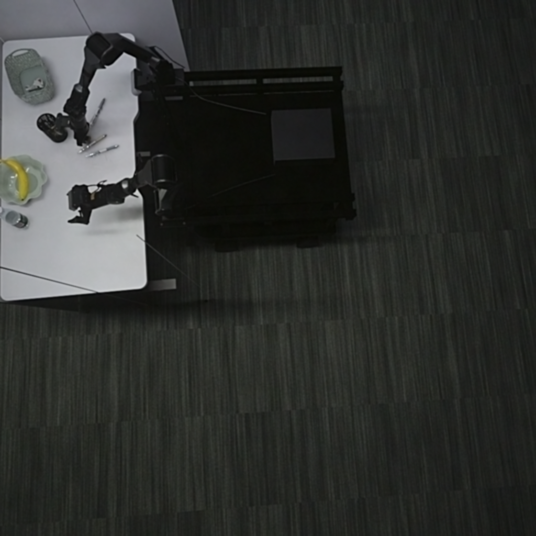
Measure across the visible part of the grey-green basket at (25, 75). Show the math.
Actual span ≈ 16.3 cm
Edges: (9, 83), (47, 70)
Apparent span = sqrt((47 - 9)^2 + (83 - 70)^2) = 40 px
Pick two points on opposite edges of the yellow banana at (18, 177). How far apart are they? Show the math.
Actual span ≈ 16.1 cm
Edges: (9, 159), (27, 194)
Apparent span = sqrt((27 - 9)^2 + (194 - 159)^2) = 39 px
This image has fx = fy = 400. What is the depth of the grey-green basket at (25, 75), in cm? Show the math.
Depth = focal length * actual span / apparent span = 400 * 16.3 / 40 = 163.0 cm
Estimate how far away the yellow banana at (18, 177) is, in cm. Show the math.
Depth = focal length * actual span / apparent span = 400 * 16.1 / 39 = 165.1 cm
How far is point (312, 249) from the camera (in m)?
2.470
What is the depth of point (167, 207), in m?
1.495
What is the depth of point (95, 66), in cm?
140.6
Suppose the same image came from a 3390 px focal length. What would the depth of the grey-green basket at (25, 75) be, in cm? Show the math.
Depth = focal length * actual span / apparent span = 3390 * 16.3 / 40 = 1381.4 cm
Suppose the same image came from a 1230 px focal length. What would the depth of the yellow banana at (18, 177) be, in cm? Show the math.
Depth = focal length * actual span / apparent span = 1230 * 16.1 / 39 = 507.8 cm
